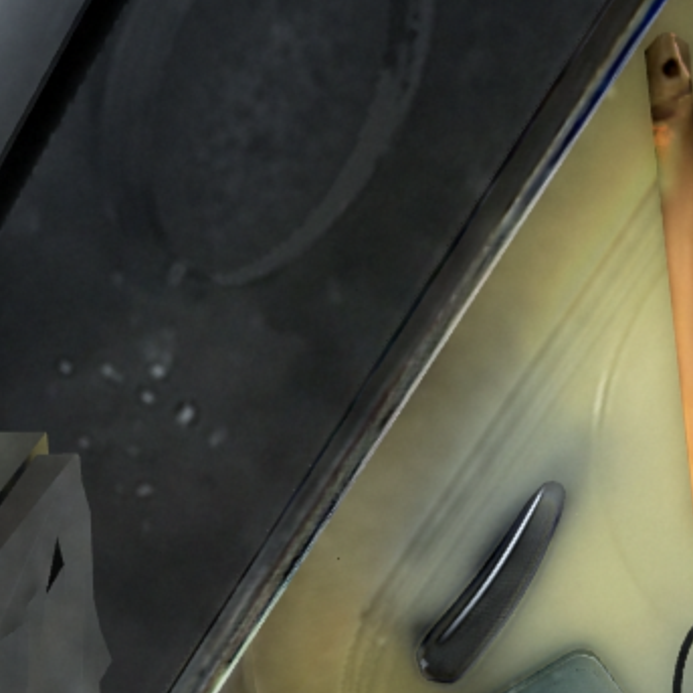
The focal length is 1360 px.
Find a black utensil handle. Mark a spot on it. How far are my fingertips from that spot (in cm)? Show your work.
Where the fingertips would meet: at (445, 577), depth: about 7.2 cm
Black utensil handle: at (504, 595), depth: about 49.1 cm
Forward = object depth - fingertip depth = 49.1 - 7.2 = 41.9 cm
Right of the fingertips: about 2.9 cm
Down from the fingertips: about 7.5 cm
Straight-line distance = sqrt(forward^2 + right^2 + down^2) = sqrt(41.9^2 + 2.9^2 + 7.5^2) = 42.7 cm
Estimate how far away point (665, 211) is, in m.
0.45
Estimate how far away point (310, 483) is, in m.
0.34
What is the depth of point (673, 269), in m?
0.46
